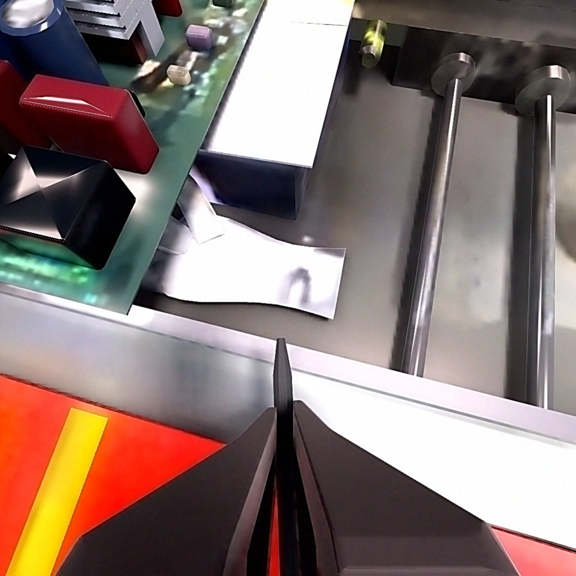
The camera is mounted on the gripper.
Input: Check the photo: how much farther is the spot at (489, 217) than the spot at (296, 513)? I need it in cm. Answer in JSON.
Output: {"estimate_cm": 22.0}
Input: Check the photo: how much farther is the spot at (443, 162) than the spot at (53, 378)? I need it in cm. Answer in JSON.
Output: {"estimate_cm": 13.2}
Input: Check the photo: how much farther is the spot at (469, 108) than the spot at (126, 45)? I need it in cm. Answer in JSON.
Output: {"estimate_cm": 12.5}
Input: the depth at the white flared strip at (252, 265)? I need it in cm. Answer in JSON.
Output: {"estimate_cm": 28.2}
